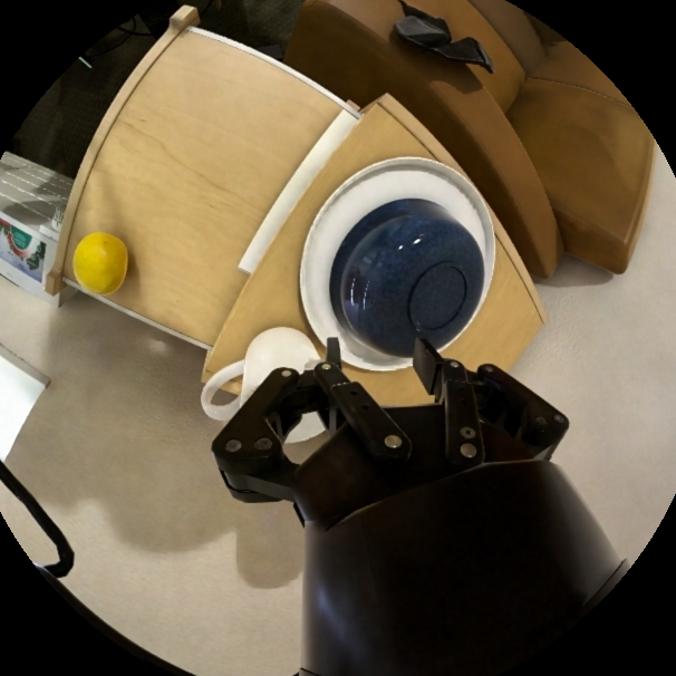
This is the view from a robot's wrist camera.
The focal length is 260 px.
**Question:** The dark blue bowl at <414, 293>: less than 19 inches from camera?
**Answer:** yes

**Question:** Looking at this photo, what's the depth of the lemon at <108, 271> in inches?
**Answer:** 7.0

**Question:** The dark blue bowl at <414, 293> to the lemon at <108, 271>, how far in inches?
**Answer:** 11.6

